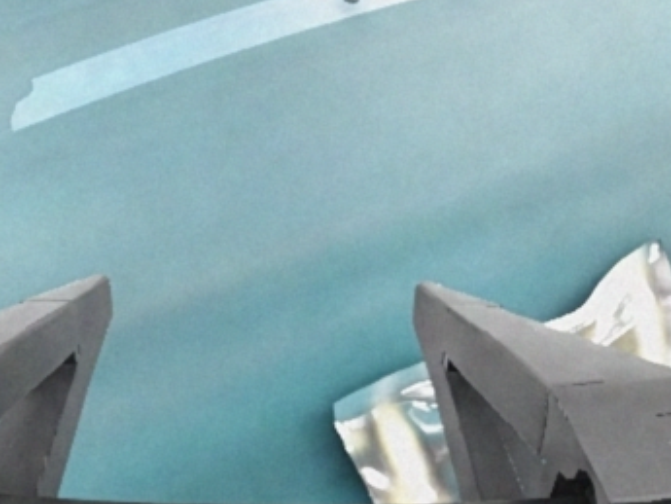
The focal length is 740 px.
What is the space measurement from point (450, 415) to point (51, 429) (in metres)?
0.077

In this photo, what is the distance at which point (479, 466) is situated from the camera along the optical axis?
0.417 feet

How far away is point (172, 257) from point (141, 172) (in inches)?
1.37

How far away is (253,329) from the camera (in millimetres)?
284

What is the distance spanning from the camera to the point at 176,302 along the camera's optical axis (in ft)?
0.904

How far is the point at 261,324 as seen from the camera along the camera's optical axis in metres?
0.285

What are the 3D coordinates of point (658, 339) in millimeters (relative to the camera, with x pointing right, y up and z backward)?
(156, -41, -330)

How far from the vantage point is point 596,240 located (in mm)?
333

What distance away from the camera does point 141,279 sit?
0.272 metres

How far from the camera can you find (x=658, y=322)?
1.085ft

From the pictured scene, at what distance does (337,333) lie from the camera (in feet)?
0.965

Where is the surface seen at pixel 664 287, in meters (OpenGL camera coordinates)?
(0.157, -0.016, -0.329)

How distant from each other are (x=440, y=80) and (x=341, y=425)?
150 millimetres

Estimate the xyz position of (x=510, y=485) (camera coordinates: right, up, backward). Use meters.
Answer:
(0.032, -0.042, -0.126)

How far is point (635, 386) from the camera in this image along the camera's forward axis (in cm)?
9.4

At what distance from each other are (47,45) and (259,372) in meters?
0.153
